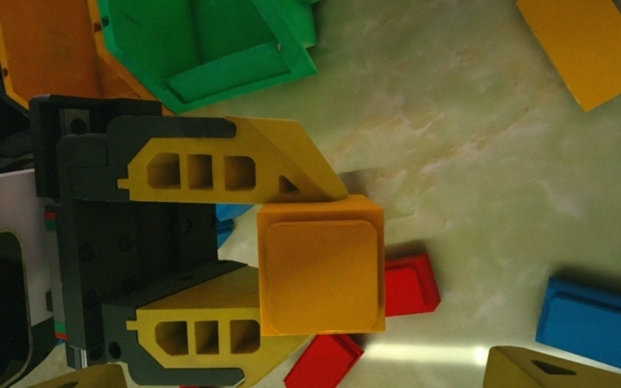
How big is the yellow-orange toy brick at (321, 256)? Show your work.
True span: about 3.4 cm
Edges: (319, 202), (324, 333)
Span in the image = sqrt((324 - 319)^2 + (333 - 202)^2) = 131 px
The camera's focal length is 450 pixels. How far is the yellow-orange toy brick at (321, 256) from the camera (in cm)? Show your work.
Distance = focal length * true span / span in the image = 450 * 3.4 / 131 = 11.7 cm
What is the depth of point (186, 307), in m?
0.138
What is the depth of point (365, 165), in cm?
29.6
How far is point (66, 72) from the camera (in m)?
0.381
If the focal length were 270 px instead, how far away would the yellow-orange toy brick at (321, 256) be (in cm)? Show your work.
Distance = focal length * true span / span in the image = 270 * 3.4 / 131 = 7.0 cm
